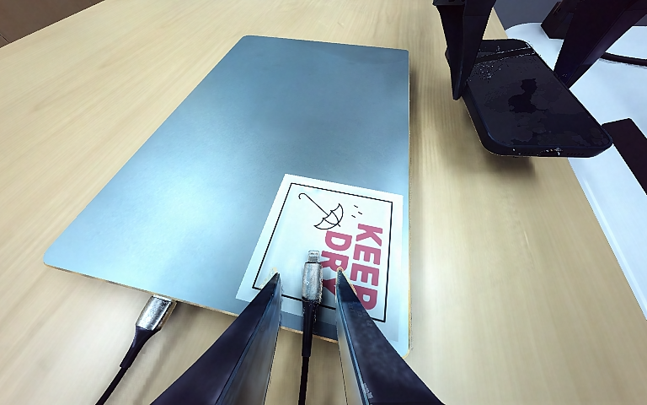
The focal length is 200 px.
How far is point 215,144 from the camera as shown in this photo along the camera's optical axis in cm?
17.1

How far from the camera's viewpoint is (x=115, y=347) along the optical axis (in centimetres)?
11.9

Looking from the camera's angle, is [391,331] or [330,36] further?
[330,36]

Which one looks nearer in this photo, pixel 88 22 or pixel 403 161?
pixel 403 161

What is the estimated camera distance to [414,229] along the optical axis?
153mm

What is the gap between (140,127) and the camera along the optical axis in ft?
0.713

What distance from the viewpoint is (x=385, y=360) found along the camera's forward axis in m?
0.056

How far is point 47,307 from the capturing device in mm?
130

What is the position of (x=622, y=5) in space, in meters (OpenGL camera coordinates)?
(0.212, 0.140, -0.140)

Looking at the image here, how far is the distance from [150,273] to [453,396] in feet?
0.604

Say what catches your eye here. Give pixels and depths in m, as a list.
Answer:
- black cable (302, 391): 0.091 m
- black phone (506, 101): 0.164 m
- charging plug (309, 310): 0.103 m

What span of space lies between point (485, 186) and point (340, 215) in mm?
137

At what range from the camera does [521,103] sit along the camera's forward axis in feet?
0.533

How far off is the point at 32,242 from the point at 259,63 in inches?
10.27

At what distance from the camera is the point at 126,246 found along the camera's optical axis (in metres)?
0.126

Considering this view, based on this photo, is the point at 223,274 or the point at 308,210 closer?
the point at 223,274

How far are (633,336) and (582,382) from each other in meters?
0.048

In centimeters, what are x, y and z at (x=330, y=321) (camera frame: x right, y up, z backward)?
(0.4, -6.4, -10.5)
